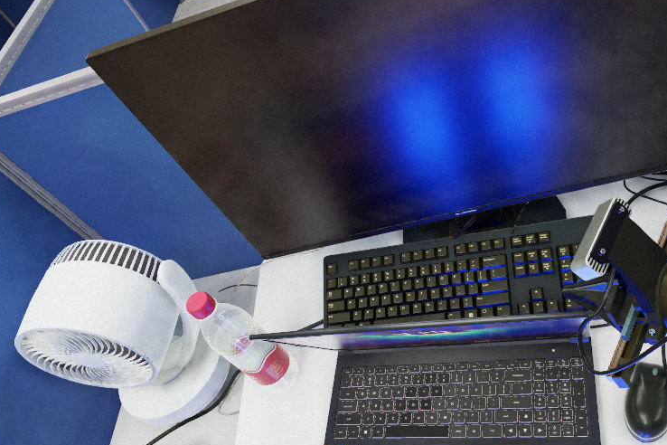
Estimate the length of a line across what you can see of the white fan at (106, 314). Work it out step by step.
Real size ≈ 30.4 cm
Opposite edges: (40, 281), (226, 375)
Apparent size = sqrt((226 - 40)^2 + (375 - 281)^2) = 208 px
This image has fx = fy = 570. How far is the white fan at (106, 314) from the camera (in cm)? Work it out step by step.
Depth = focal length * real size / apparent size = 570 * 30.4 / 208 = 83.3 cm
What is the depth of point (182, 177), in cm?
91.7
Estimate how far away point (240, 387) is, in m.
0.961
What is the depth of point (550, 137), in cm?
65.6
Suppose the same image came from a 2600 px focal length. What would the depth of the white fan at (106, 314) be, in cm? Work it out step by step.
Depth = focal length * real size / apparent size = 2600 * 30.4 / 208 = 380.0 cm
